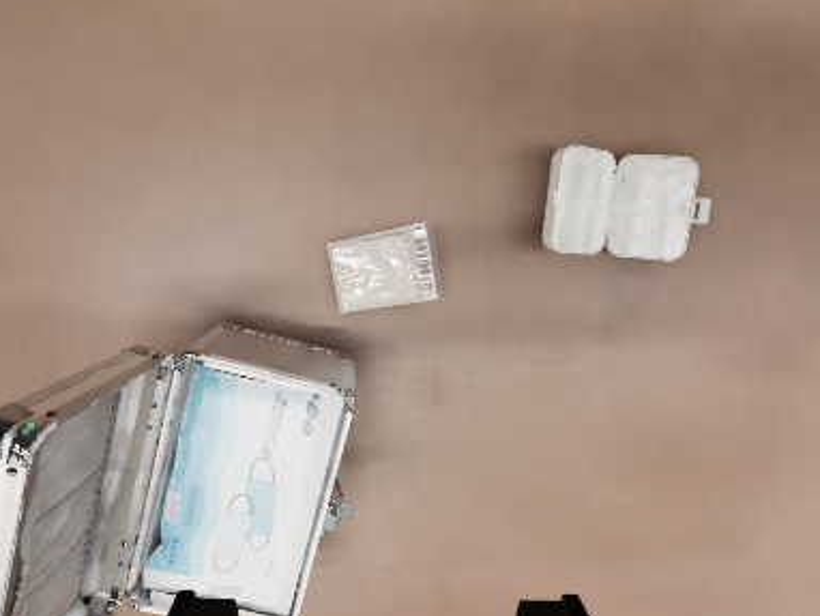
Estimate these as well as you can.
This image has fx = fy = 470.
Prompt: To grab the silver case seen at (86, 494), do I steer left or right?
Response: left

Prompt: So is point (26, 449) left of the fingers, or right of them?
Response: left

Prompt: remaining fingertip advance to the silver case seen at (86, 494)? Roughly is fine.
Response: 23 cm

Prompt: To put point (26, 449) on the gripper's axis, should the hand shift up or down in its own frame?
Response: down

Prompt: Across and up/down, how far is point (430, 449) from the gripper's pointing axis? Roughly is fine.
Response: right 8 cm, down 20 cm

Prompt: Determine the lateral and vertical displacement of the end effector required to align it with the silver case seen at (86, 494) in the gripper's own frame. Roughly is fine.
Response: left 22 cm, down 14 cm

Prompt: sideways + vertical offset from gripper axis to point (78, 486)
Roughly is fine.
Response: left 22 cm, down 12 cm

